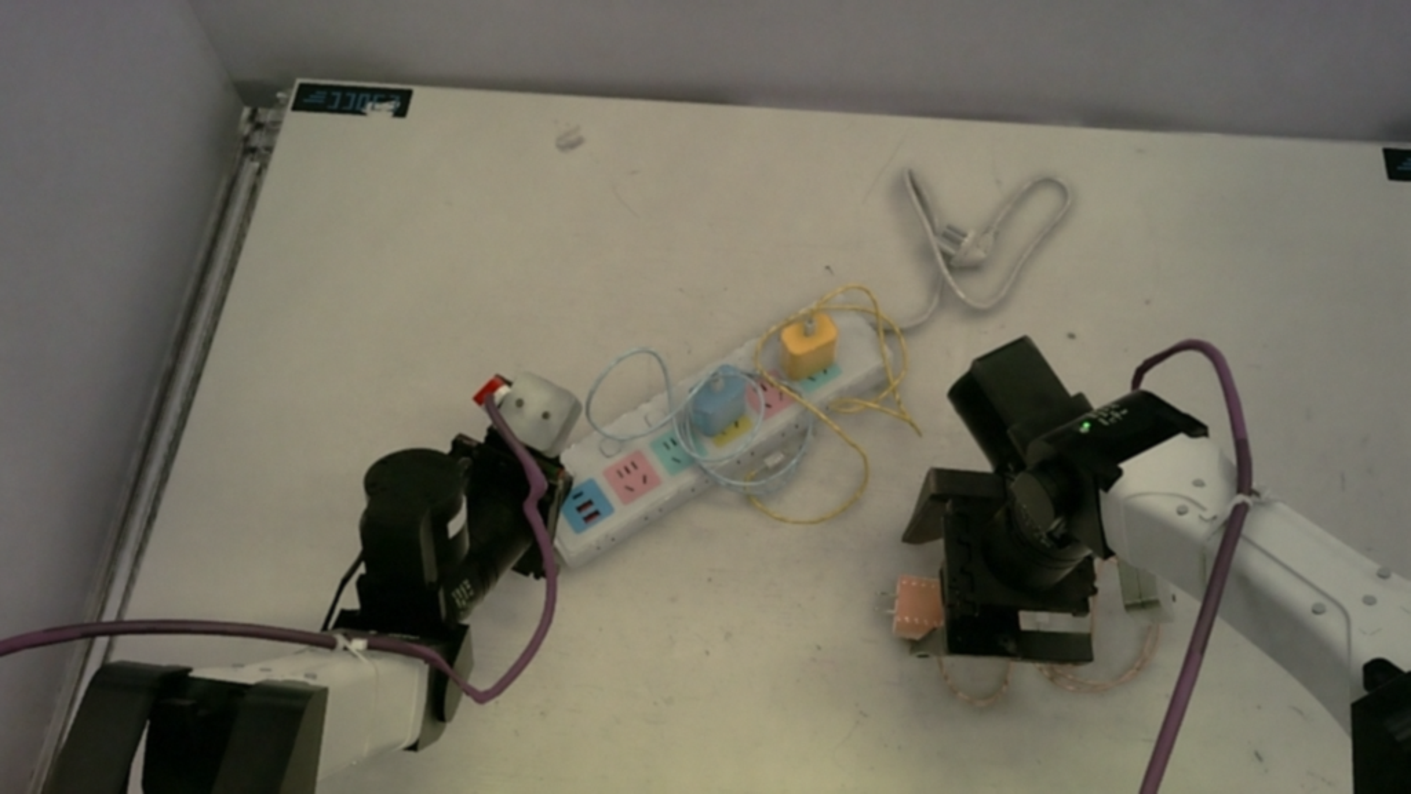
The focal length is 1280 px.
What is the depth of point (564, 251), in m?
1.103
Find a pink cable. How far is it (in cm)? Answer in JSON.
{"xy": [1130, 674], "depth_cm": 90.9}
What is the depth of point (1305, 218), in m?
1.095
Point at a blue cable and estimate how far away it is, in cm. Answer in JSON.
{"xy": [591, 422], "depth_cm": 86.4}
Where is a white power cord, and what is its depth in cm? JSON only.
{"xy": [970, 255], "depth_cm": 105.9}
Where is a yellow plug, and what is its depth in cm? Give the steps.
Location: (805, 360)
Edge pixels: (779, 360), (838, 330)
Size in pixels = sqrt((838 - 779)^2 + (360 - 330)^2) = 66 px
Physical size ≈ 5.3 cm
Distance = focal length * physical size / size in pixels = 1280 * 5.3 / 66 = 102.8 cm
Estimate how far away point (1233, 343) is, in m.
1.040
